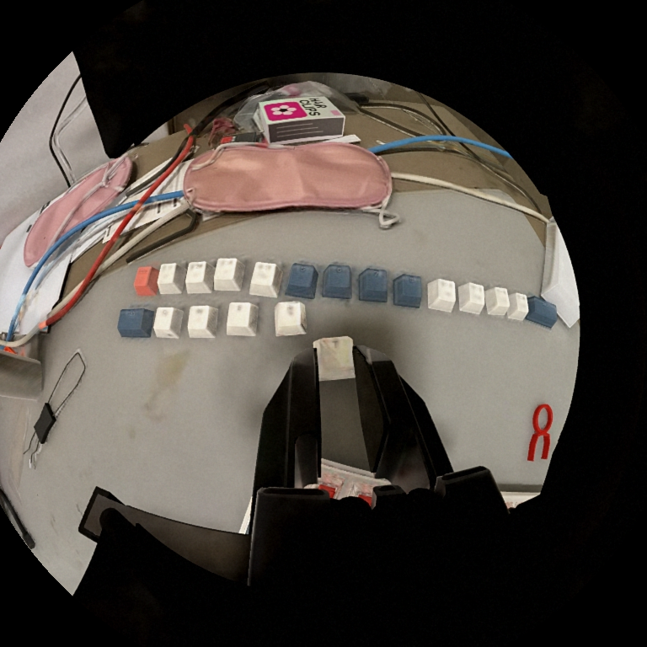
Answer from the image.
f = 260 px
Prompt: Between the black wire clip at pixel (51, 419) and the white keycap at pixel (296, 323), how far is it? Round it. Use a full sentence.
Response: The Euclidean distance from the white keycap at pixel (296, 323) to the black wire clip at pixel (51, 419) measures 0.22 m.

Prompt: Is the gap between the camera and the clear plastic bag at pixel (344, 104) smaller than 0.1 m?
Response: no

Prompt: Determine whether the pink sleep mask at pixel (293, 179) is positioned at a distance of less than 0.1 m from the camera.
Response: no

Prompt: Of the two, pixel (334, 182) and the white keycap at pixel (296, 323), which one is farther back? Use a full sentence.
Response: Between pixel (334, 182) and the white keycap at pixel (296, 323), the one lying at greater depth is pixel (334, 182).

Prompt: Does pixel (334, 113) lie farther from the camera than pixel (368, 388)?
Response: yes

Prompt: is the black hex key at pixel (167, 240) closer than 0.07 m to the camera
Response: no

